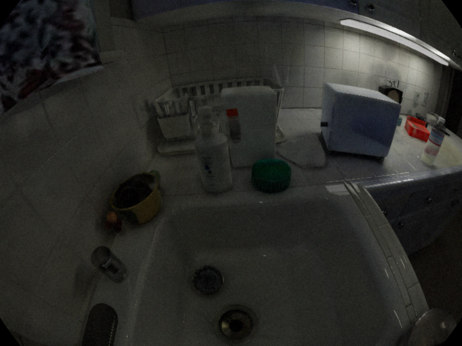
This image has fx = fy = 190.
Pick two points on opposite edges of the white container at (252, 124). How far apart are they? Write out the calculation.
Real span ≈ 12.4 cm
Opposite edges: (226, 127), (276, 123)
Span in pixels = √((276 - 226)² + (127 - 123)²) = 50 px
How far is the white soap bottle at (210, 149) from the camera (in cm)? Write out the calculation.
Real span ≈ 6.9 cm
Opposite edges: (195, 151), (227, 148)
Span in pixels = √((227 - 195)² + (151 - 148)²) = 32 px
Distance = focal length · real span / span in pixels = 190 · 6.9 / 32 = 41.0 cm
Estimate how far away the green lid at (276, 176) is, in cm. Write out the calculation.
Real span ≈ 9.3 cm
Opposite edges: (251, 176), (291, 176)
Span in pixels = 291 - 251 = 40 px
Distance = focal length · real span / span in pixels = 190 · 9.3 / 40 = 44.2 cm
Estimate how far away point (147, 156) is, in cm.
58.0
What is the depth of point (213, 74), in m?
0.809
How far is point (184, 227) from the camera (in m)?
0.447
